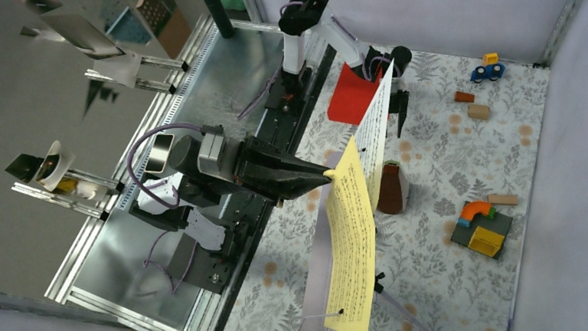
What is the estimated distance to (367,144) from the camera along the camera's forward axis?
0.594 meters

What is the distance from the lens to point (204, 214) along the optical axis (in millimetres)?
1329

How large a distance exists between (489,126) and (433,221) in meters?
0.360

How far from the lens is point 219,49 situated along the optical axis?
5.451 feet

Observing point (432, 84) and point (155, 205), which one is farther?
point (432, 84)

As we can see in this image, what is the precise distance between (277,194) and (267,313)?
2.256 feet

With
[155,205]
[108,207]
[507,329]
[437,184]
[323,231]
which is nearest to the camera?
[323,231]

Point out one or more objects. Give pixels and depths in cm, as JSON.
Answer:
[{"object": "wooden block", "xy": [507, 201], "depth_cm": 114.9}, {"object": "orange curved toy", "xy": [472, 210], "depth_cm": 113.9}, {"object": "yellow sheet music", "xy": [351, 180], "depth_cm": 49.2}, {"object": "toy vehicle", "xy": [491, 71], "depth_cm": 130.6}]

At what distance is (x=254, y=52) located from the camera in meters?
1.614

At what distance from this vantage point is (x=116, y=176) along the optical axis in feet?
4.905

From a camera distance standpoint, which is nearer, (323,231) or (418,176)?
(323,231)

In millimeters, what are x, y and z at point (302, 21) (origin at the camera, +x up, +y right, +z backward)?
(373, 23, -1066)

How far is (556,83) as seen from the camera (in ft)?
3.905

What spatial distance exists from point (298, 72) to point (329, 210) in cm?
73.1

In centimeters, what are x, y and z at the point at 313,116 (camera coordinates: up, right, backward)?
(16.8, 6.8, -142.8)

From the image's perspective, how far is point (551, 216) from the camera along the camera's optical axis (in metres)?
0.930

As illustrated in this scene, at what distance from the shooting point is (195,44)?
1708 millimetres

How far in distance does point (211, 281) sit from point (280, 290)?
207 mm
